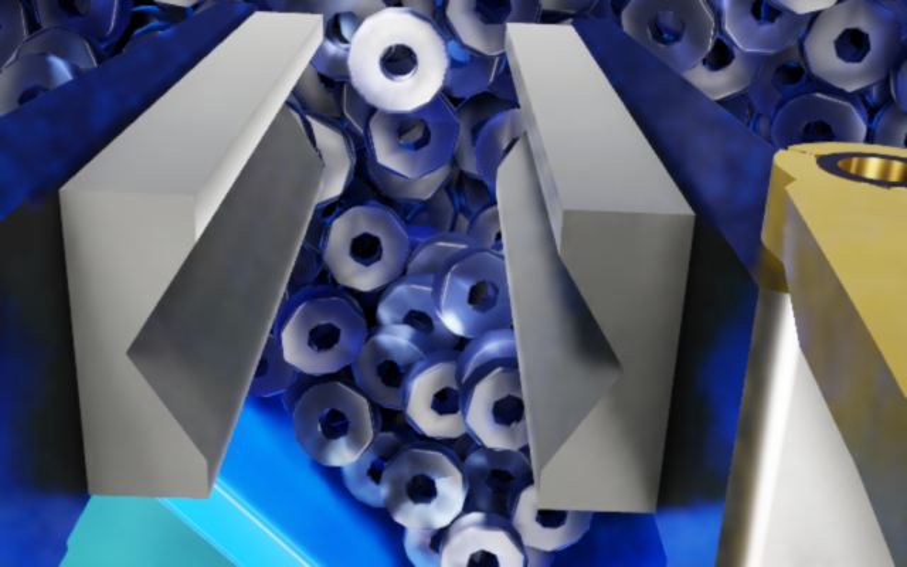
1. lateral delta fingertips to the loose silvery ring at 432,47
0.2 centimeters to the right
2. lateral delta fingertips to the spot at 570,10
2.3 centimeters to the right
3. lateral delta fingertips to the spot at 342,226
1.3 centimeters to the left
4. lateral delta fingertips to the spot at 121,503
6.1 centimeters to the left
5. Along the approach direction, how far must the gripper still advance to reach the loose silvery ring at 432,47?
3.0 centimeters
6. Project the fingertip-to-spot at 570,10 vector onto the approach axis: how long is it?
4.2 centimeters
